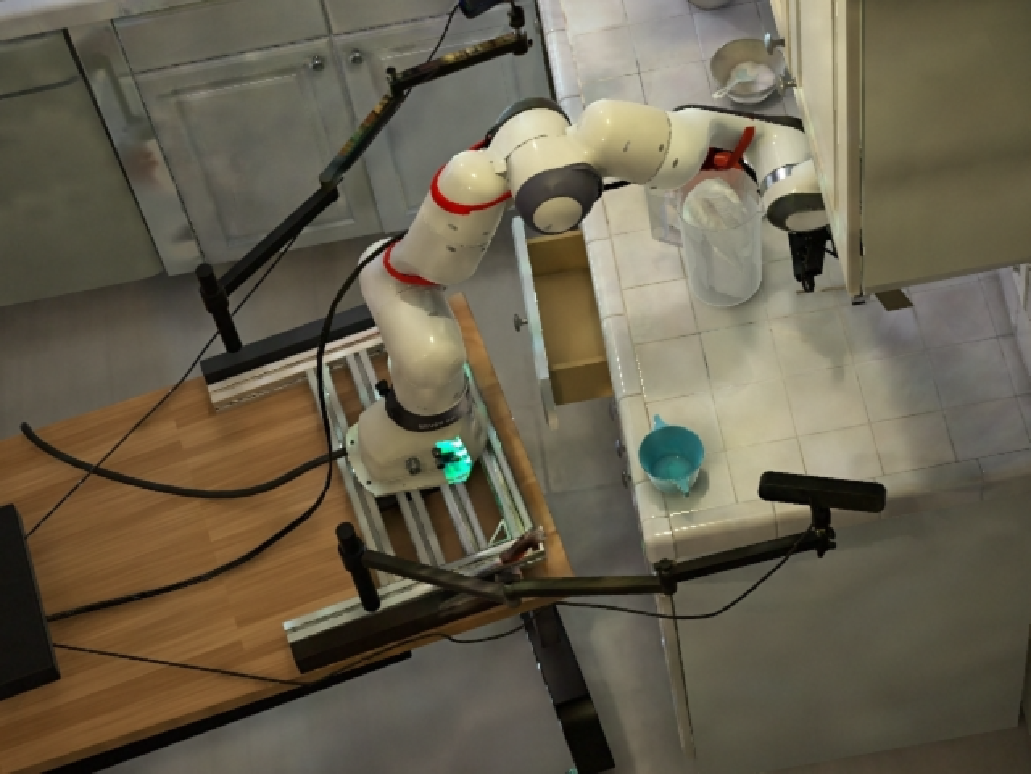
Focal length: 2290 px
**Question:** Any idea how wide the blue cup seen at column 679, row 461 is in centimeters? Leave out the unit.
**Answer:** 10

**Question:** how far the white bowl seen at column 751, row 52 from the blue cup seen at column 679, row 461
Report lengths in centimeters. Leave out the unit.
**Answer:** 80

